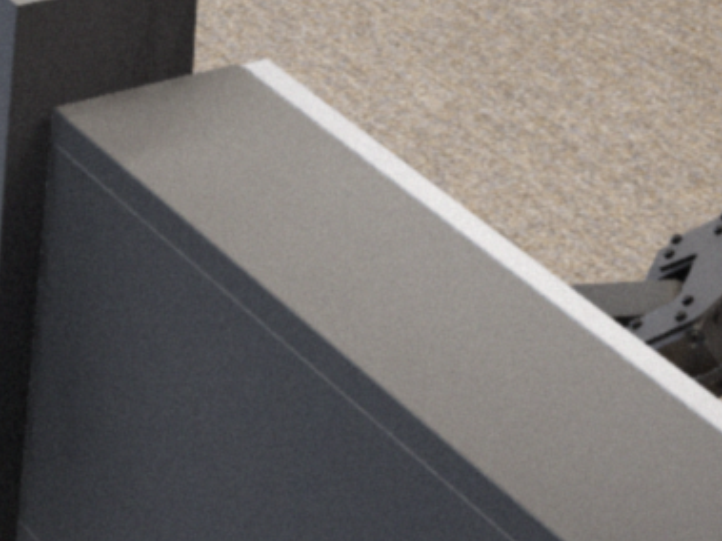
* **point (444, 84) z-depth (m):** 2.882
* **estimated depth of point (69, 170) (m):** 0.686
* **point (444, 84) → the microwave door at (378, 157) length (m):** 2.204
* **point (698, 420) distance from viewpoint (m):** 0.605
